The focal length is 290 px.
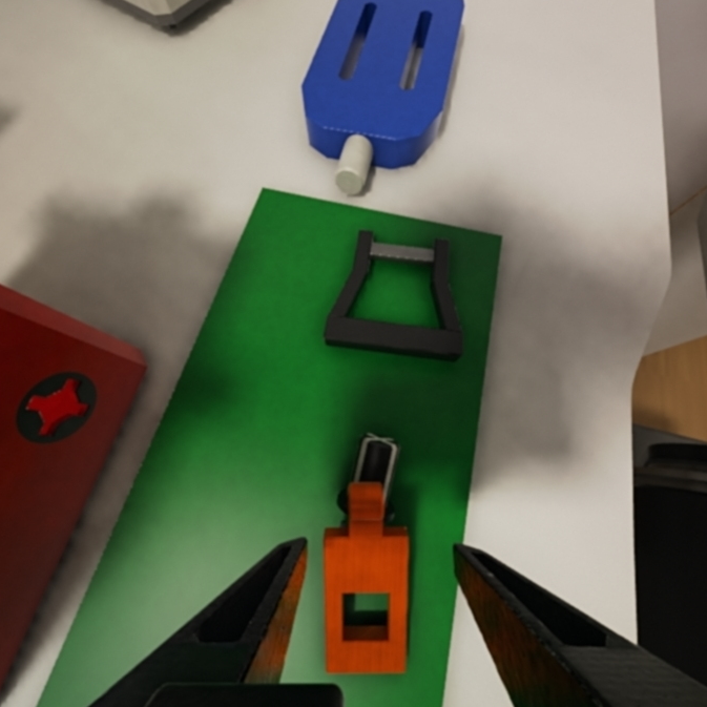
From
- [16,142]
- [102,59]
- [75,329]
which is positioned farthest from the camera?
[102,59]

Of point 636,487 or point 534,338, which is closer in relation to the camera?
point 534,338

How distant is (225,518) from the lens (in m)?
0.126

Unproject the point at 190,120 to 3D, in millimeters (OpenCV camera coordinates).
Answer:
(-113, -162, 213)

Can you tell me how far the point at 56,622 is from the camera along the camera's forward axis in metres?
0.118

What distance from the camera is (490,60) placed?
9.08 inches

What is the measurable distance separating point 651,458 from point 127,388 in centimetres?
42.0

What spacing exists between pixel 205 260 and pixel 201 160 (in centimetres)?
7.9

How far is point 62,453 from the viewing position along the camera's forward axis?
0.383ft

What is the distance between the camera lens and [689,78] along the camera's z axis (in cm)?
35.3

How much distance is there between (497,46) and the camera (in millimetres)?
236

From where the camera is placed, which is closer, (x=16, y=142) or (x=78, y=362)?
(x=78, y=362)

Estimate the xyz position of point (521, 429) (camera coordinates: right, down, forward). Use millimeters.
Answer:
(84, 38, 141)

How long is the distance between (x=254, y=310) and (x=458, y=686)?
0.619ft

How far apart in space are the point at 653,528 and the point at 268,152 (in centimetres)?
41.6

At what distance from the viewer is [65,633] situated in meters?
0.117

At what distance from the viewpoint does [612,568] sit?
0.121m
